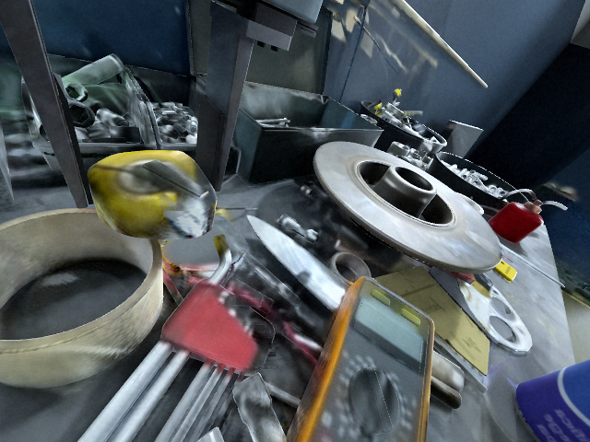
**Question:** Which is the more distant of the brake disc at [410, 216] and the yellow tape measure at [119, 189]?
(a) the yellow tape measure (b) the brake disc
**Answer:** b

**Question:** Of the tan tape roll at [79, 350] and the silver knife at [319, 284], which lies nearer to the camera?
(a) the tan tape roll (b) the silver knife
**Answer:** a

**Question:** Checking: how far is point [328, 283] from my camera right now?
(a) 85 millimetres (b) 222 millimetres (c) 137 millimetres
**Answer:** b

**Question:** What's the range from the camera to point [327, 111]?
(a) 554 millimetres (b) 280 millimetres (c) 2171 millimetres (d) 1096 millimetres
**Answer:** a

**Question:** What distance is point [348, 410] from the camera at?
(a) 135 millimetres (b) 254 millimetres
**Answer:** a

